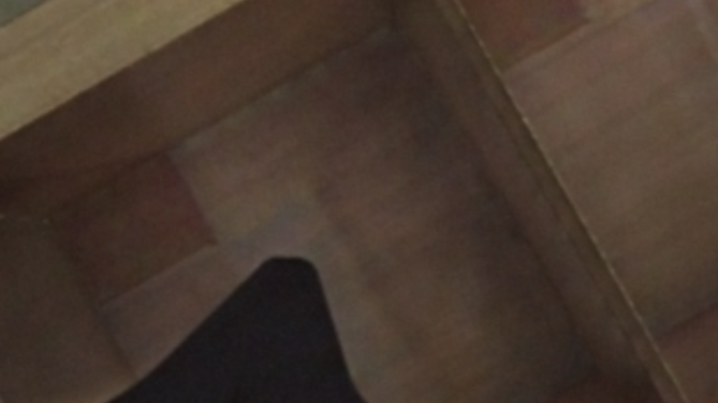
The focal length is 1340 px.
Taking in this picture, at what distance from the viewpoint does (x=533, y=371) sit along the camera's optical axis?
8.63 inches

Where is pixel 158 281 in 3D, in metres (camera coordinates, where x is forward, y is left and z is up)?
(0.223, 0.033, -0.013)

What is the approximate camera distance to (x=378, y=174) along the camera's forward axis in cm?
22.2

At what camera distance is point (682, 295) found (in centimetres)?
21.8

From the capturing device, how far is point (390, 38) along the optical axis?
223 mm

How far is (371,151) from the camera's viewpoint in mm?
222

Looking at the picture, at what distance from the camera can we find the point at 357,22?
0.208 m

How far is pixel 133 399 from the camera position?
9.2 cm

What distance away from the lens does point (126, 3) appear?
0.159 metres

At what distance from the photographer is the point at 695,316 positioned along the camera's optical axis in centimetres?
21.6
